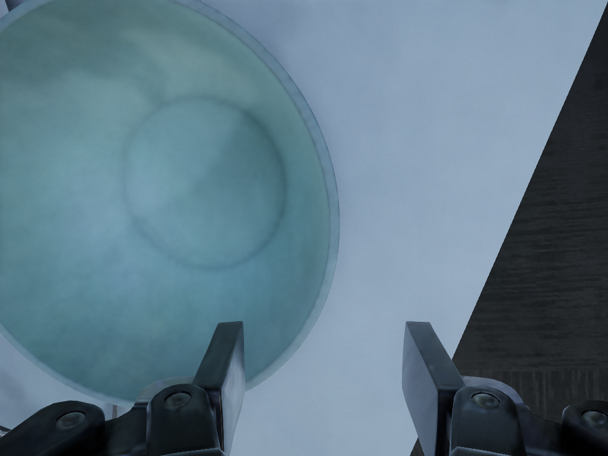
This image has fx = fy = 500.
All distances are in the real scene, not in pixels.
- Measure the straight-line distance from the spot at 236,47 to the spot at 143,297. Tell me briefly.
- Looks like 12.6 cm.
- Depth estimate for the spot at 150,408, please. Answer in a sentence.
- I'd say 9.4 cm.
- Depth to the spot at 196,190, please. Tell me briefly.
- 24.2 cm.
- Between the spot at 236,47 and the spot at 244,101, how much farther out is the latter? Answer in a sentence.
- My estimate is 4.6 cm.
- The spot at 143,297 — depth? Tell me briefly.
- Estimated at 23.5 cm.
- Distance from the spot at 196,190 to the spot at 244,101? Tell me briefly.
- Close to 5.1 cm.
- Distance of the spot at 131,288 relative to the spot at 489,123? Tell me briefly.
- Somewhere around 17.8 cm.
